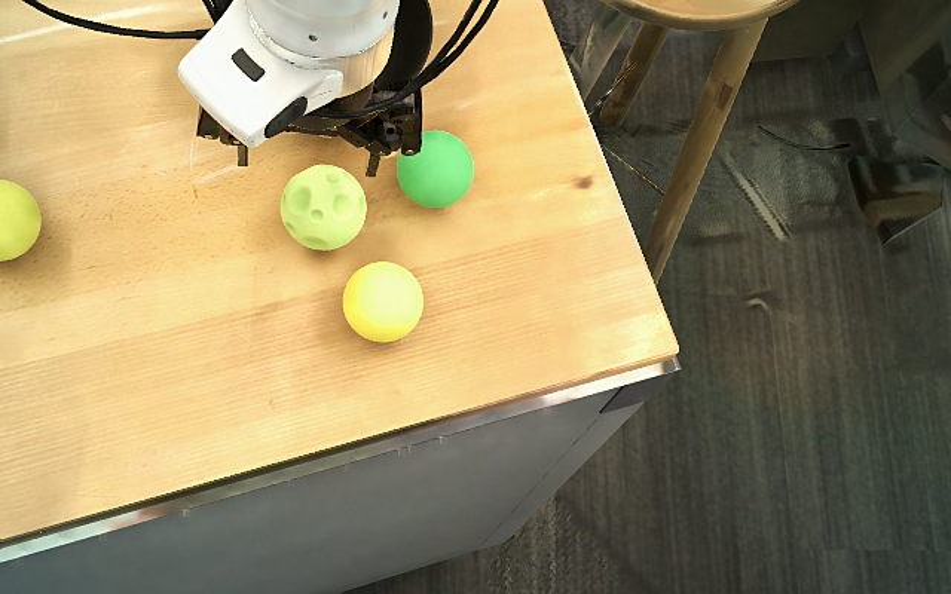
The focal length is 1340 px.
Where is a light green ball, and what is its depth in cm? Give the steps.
Location: (335, 213)
Endpoints: (292, 176), (353, 237)
Apparent size = sqrt((353 - 292)^2 + (237 - 176)^2) = 86 px
Physical size: about 6.4 cm
Distance from the camera = focal length * physical size / apparent size = 1340 * 6.4 / 86 = 99.7 cm
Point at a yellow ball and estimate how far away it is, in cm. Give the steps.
Location: (372, 291)
Endpoints: (343, 301), (423, 301)
Apparent size = 423 - 343 = 80 px
Physical size: about 5.9 cm
Distance from the camera = focal length * physical size / apparent size = 1340 * 5.9 / 80 = 98.8 cm
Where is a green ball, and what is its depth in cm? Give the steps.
Location: (443, 170)
Endpoints: (408, 197), (463, 142)
Apparent size = sqrt((463 - 408)^2 + (197 - 142)^2) = 78 px
Physical size: about 6.0 cm
Distance from the camera = focal length * physical size / apparent size = 1340 * 6.0 / 78 = 103.1 cm
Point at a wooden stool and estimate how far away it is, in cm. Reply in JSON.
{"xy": [620, 95], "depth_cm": 205.1}
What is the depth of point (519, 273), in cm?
106.8
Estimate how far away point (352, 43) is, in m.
0.750
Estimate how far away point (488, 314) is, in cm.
105.1
